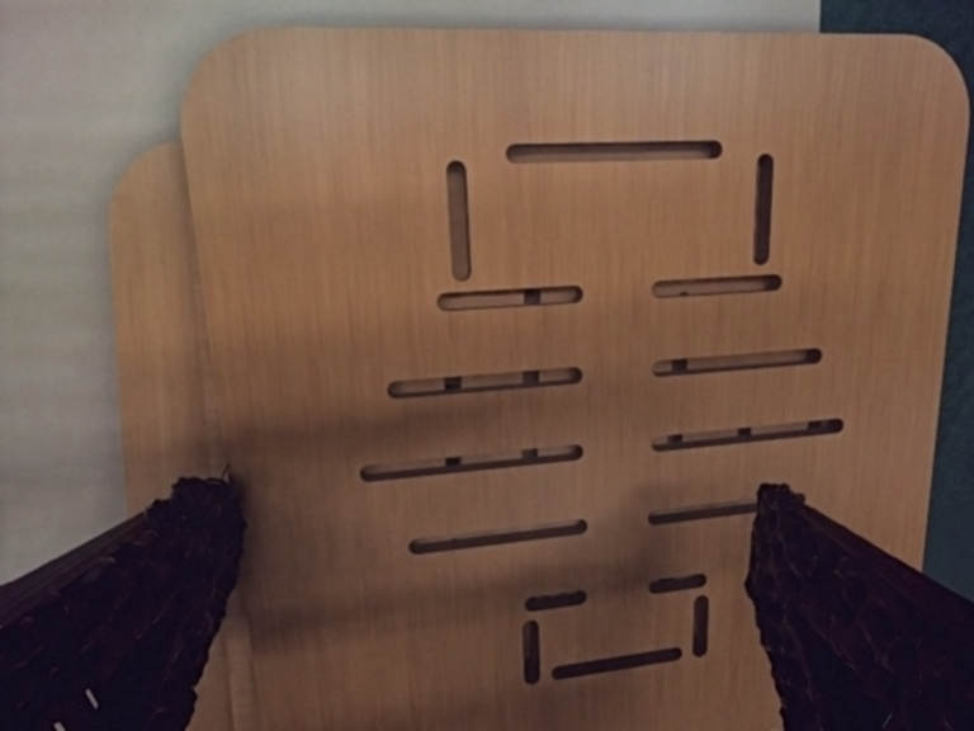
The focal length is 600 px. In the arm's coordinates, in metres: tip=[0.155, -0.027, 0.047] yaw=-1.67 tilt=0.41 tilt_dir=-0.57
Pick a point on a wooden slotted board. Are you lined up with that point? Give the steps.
Wooden slotted board: at (334, 136)
Where the gripper would land: (480, 489)
Offset right in the picture ~ -0.025 m
Offset up in the picture ~ 0.061 m
Picture right, in the arm's axes = (cos(yaw), sin(yaw)) = (cos(-1.67), sin(-1.67)) = (-0.099, -0.995)
Picture up, in the arm's axes = (-sin(yaw), cos(yaw)) = (0.995, -0.099)
Move = offset right * picture right + offset up * picture up = -0.025 * (-0.099, -0.995) + 0.061 * (0.995, -0.099) = (0.063, 0.019) m
Target = tip + move = (0.155, -0.027) + (0.063, 0.019) = (0.218, -0.008) m
Length of the move = sqrt(0.063**2 + 0.019**2) = 0.066 m
Lined up (within 0.02 m)? 0.066 >= 0.02, so no
